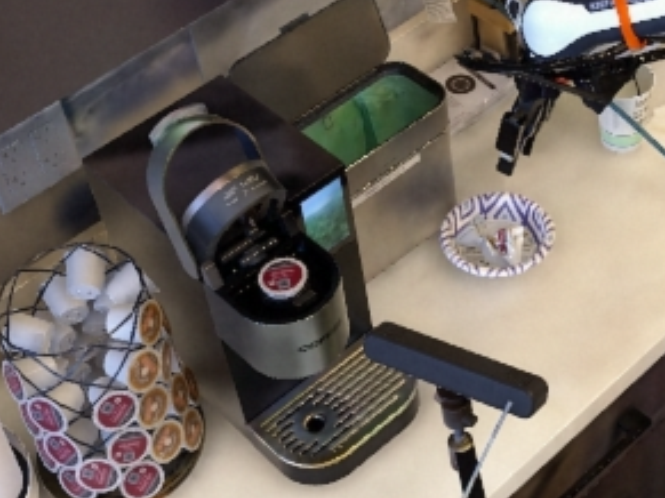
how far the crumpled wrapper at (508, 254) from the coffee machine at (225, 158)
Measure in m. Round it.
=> 0.4
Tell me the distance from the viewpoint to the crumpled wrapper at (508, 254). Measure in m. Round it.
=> 1.8
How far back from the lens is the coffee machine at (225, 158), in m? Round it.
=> 1.6
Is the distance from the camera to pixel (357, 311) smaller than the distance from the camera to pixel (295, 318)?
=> No
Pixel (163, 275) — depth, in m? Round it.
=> 1.6
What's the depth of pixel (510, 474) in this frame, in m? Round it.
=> 1.6
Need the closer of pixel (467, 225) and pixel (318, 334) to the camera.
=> pixel (318, 334)
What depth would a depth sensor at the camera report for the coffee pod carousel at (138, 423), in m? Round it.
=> 1.6
